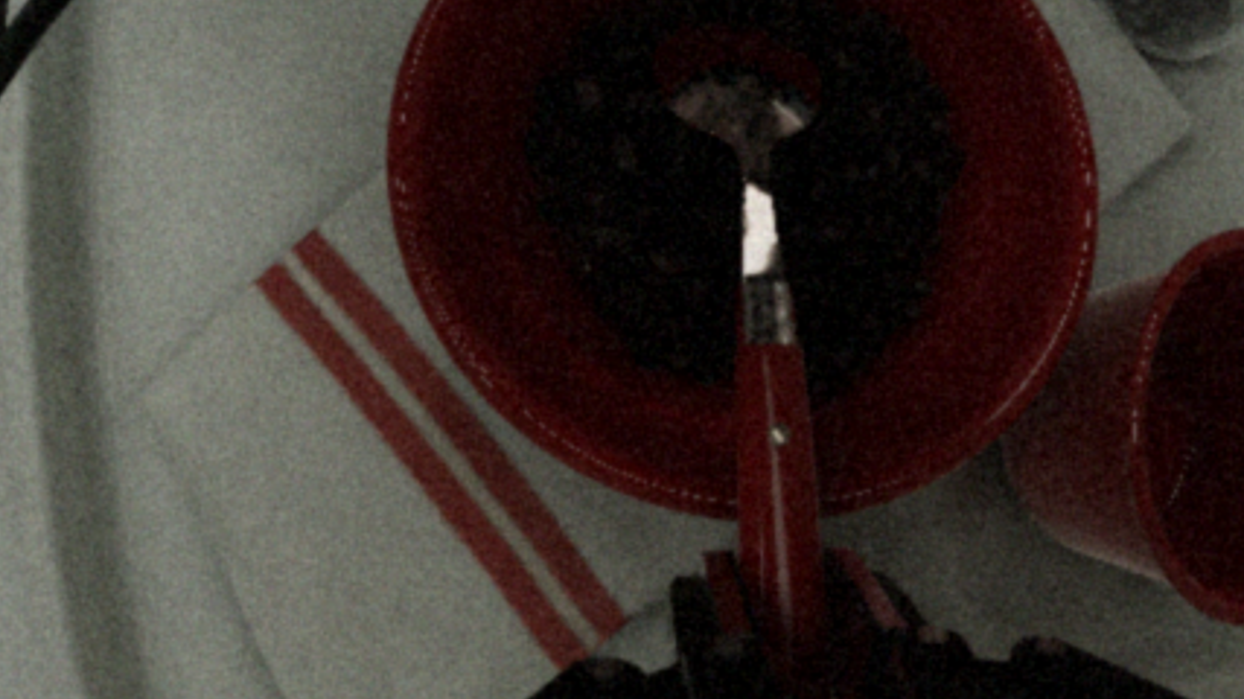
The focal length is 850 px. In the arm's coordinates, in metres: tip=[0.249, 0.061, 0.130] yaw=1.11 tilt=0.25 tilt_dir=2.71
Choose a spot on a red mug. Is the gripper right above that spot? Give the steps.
Red mug: pixel (1175, 426)
Going straight down, the gripper lands at: (727, 547)
Error right in the picture ≈ 0.149 m
Error up in the picture ≈ 0.034 m
Picture right, in the arm's axes = (cos(yaw), sin(yaw)) = (cos(1.11), sin(1.11)) = (0.445, 0.896)
Picture up, in the arm's axes = (-sin(yaw), cos(yaw)) = (-0.896, 0.445)
Move = error right · picture right + error up · picture up = 0.149 · (0.445, 0.896) + 0.034 · (-0.896, 0.445) = (0.036, 0.149) m
Goal = tip + move = (0.249, 0.061) + (0.036, 0.149) = (0.285, 0.210) m
Distance to move = √(0.036² + 0.149²) = 0.153 m
Lined up (within 0.02 m)? 0.153 ≥ 0.02, so no
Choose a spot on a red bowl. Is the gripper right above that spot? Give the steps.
Red bowl: pixel (441, 109)
Going straight down, the gripper lands at: (727, 547)
Error right in the picture ≈ -0.069 m
Error up in the picture ≈ 0.106 m
Picture right, in the arm's axes = (cos(yaw), sin(yaw)) = (cos(1.11), sin(1.11)) = (0.445, 0.896)
Picture up, in the arm's axes = (-sin(yaw), cos(yaw)) = (-0.896, 0.445)
Move = error right · picture right + error up · picture up = -0.069 · (0.445, 0.896) + 0.106 · (-0.896, 0.445) = (-0.126, -0.015) m
Goal = tip + move = (0.249, 0.061) + (-0.126, -0.015) = (0.123, 0.046) m
Distance to move = √((-0.126)² + (-0.015)²) = 0.127 m
Lined up (within 0.02 m)? 0.127 ≥ 0.02, so no
